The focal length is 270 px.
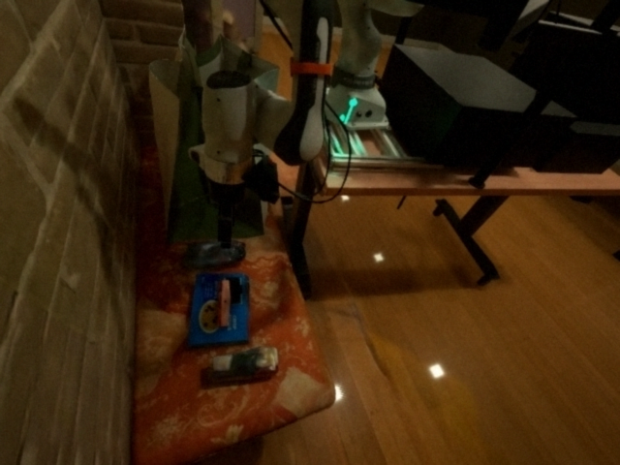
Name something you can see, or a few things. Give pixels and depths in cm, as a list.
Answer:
- orange snack bar (223, 287): 74.2 cm
- box (202, 325): 67.6 cm
- dark packet (218, 258): 79.2 cm

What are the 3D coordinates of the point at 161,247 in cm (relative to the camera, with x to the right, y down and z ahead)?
(-44.9, 4.5, 82.8)

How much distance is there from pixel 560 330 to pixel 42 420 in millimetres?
2036

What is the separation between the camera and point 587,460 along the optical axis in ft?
3.548

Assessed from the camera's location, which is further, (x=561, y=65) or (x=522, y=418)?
(x=522, y=418)

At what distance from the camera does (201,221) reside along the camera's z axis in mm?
862

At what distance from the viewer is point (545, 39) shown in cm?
45.7

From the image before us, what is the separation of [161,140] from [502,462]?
1580mm

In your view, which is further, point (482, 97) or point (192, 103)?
point (482, 97)

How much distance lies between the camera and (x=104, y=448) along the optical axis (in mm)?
432

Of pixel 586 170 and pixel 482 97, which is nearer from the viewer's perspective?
pixel 482 97

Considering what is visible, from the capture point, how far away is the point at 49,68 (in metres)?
0.434

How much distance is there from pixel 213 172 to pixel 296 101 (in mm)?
198

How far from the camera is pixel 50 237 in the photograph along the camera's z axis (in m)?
0.367

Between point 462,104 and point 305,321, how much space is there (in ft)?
2.298

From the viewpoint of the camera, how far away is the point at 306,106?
1.435 feet

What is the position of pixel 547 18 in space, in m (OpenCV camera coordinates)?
(0.800, -0.719, 0.923)

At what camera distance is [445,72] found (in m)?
0.844
